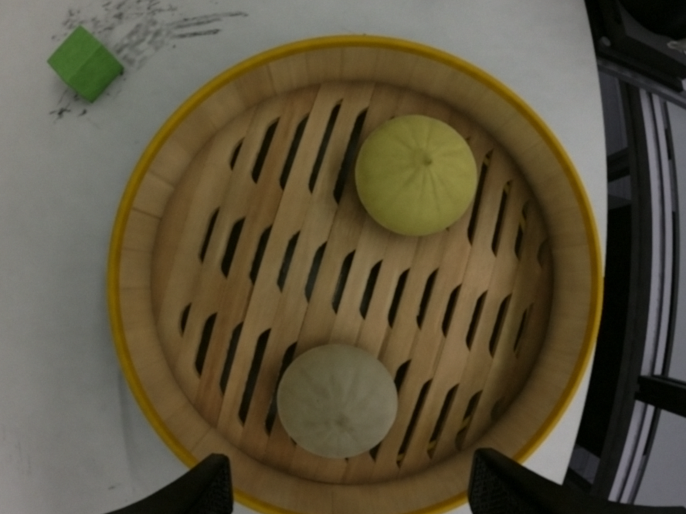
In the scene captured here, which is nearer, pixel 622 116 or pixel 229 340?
pixel 229 340

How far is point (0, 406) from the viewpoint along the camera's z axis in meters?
0.194

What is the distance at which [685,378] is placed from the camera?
0.251 metres

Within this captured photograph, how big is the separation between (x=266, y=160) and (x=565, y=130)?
191mm

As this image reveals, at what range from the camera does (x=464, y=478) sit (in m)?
0.152

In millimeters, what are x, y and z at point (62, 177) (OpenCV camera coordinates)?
(-186, -53, 206)

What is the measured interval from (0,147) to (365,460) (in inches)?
13.08

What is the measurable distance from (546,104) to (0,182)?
39.2cm

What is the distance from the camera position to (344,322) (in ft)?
0.590

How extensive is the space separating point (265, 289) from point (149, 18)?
21.4 cm

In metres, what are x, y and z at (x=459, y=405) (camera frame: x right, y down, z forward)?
(0.059, 0.075, 0.179)

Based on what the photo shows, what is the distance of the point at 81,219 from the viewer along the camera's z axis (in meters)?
0.205

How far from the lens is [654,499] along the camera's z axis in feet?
0.796

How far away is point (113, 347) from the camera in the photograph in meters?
0.201

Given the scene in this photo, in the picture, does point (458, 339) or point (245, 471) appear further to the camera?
point (458, 339)

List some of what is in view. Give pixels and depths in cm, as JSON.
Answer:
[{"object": "green block", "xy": [88, 73], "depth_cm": 18.6}, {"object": "bamboo steamer basket", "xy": [173, 235], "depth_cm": 18.0}, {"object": "yellow steamed bun", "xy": [422, 183], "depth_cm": 14.8}]

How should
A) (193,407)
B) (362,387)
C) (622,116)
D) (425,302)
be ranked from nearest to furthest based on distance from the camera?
(362,387), (193,407), (425,302), (622,116)

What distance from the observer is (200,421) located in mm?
169
